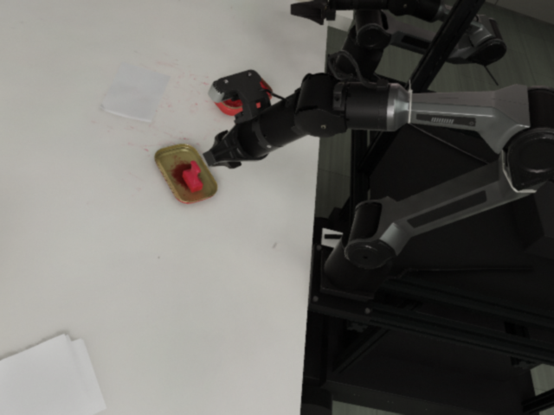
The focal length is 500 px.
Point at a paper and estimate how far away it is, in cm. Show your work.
Position in the image: (134, 103)
Opposite edges: (112, 82), (159, 102)
Apparent size = √((159 - 112)² + (102 - 82)²) = 51 px
Physical size ≈ 10.4 cm
Distance = focal length · physical size / apparent size = 500 · 10.4 / 51 = 102.0 cm
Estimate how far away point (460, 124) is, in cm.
56.9
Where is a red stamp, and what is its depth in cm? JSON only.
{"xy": [195, 185], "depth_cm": 90.7}
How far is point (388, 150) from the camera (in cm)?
117.7
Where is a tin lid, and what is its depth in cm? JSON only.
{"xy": [177, 154], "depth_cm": 96.2}
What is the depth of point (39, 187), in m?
0.843
